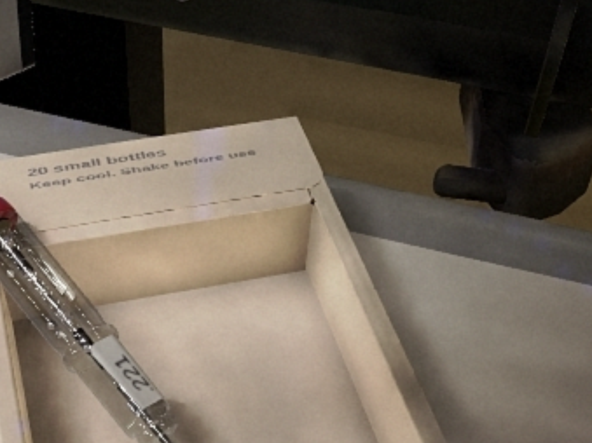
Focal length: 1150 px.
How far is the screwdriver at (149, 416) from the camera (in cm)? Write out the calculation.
True size ≈ 1.2 cm
Edges: (127, 435), (167, 402)
Size in the image = √((167 - 127)² + (435 - 402)²) = 52 px
Distance = focal length · true size / size in the image = 1150 · 1.2 / 52 = 26.5 cm
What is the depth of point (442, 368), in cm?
31.1
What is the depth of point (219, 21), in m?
0.431
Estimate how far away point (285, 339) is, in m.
0.315
